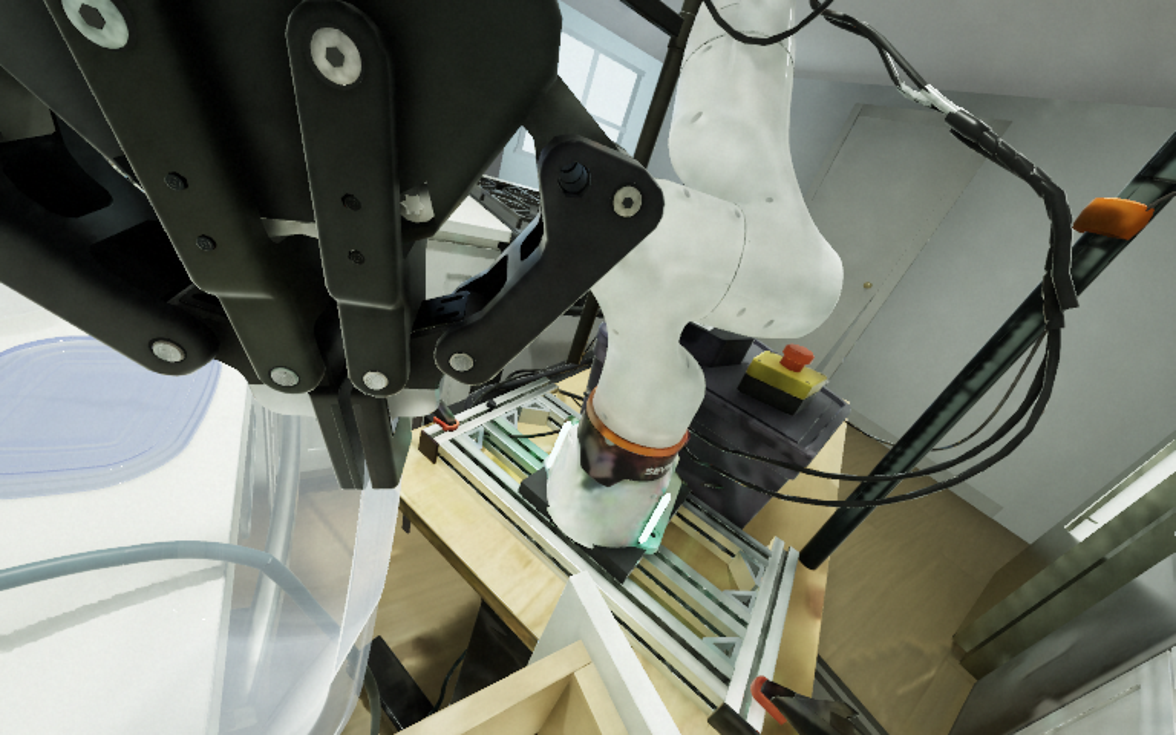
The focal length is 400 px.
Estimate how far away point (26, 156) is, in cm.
6.9
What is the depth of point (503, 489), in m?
0.525
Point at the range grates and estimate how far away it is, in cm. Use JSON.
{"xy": [486, 186], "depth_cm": 137.8}
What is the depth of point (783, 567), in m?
0.573
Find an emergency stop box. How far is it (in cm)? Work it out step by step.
Position in the image: (774, 378)
Endpoints: (771, 405), (800, 346)
Size in pixels = √((800 − 771)² + (405 − 346)²) = 66 px
Real size ≈ 9.6 cm
Depth = focal length × real size ÷ size in pixels = 400 × 9.6 ÷ 66 = 58.2 cm
